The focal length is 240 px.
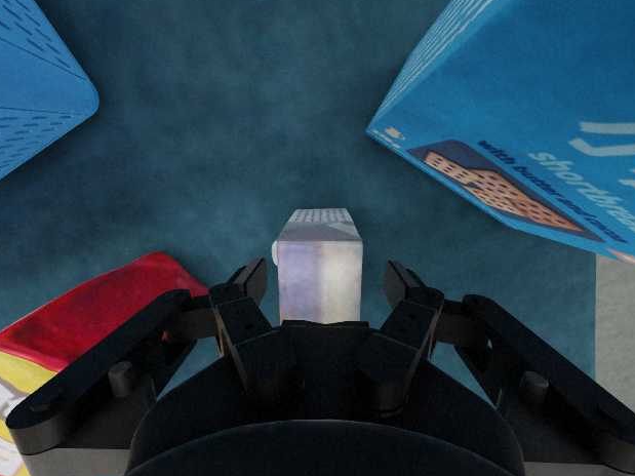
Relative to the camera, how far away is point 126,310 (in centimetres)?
15.7

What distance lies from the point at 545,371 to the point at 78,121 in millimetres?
270

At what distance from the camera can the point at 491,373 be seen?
80 millimetres

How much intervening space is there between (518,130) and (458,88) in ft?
0.07

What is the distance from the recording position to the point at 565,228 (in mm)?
118

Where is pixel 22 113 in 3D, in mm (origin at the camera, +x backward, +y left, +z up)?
(-124, 148, 62)

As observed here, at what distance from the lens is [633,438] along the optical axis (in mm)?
47

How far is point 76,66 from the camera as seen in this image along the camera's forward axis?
0.510 feet

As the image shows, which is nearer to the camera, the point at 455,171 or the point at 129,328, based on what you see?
the point at 129,328

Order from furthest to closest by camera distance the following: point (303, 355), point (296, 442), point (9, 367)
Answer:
point (9, 367), point (303, 355), point (296, 442)

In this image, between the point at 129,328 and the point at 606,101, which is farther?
the point at 129,328

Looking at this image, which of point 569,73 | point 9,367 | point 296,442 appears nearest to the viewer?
point 296,442

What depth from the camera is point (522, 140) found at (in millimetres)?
71

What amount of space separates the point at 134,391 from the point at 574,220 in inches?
6.78

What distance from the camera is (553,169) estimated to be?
0.08 m

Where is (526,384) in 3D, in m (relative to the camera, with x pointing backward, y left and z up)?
(-0.061, -0.054, -0.038)

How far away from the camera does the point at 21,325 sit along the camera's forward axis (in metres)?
0.11

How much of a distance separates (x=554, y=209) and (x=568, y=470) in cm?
9.7

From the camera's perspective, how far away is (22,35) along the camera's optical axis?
0.396 feet

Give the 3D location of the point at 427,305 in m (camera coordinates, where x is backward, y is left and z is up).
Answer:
(-0.094, -0.043, -0.027)

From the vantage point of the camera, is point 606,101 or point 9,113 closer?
point 606,101

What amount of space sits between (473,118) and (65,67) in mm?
215
